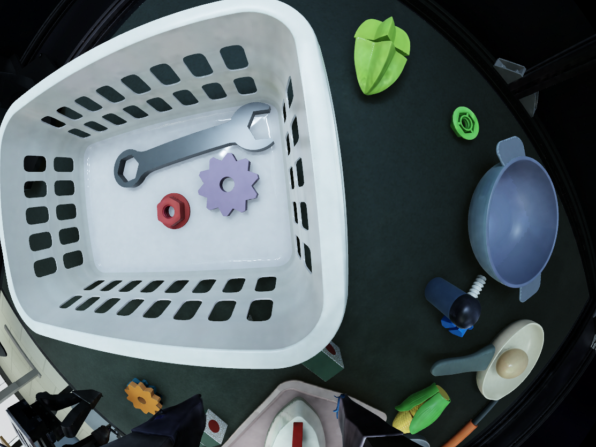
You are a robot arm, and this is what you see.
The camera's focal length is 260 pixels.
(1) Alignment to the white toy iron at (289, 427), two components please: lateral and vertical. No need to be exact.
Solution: right 1 in; down 7 in
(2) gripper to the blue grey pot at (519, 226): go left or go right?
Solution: right
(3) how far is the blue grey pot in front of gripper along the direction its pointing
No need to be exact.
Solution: approx. 5 in
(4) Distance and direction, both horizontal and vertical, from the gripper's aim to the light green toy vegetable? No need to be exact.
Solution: right 3 in; up 7 in
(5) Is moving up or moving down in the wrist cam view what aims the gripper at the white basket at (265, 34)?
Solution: up
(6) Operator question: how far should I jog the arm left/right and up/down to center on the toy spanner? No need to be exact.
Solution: left 4 in; up 4 in
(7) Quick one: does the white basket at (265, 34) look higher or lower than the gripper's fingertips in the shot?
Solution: higher
